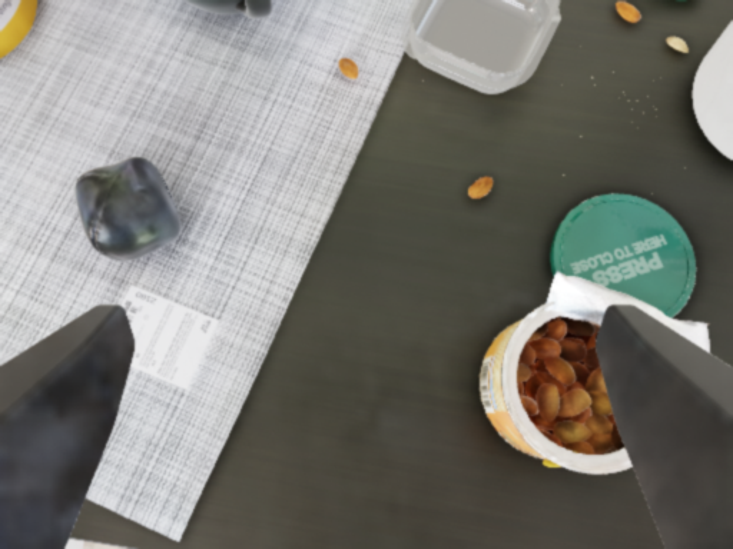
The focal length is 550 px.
What's the spatial distance between the almond located at [574, 403] and pixel [418, 330] in inches? Roughly is fine. Number only. 4
What's the spatial distance between pixel [163, 225] and pixel [291, 216] in inches? Roughly is fine. Number only. 3
What's the spatial distance between pixel [0, 495] and pixel [153, 182] in inches? Roughly is fine. Number only. 11
What's the spatial distance between pixel [514, 503] and pixel [27, 22] in inches? Roughly is fine. Number only. 18
Tell me the distance between the camera and pixel [418, 330]. Measure in inches. Roughly is fine. Number only. 13
How far off is pixel [0, 495] from whoever took this picture in inches? Roughly is fine. Number only. 3
The almond located at [574, 403] closer than 9 inches to the lens? True or false? false
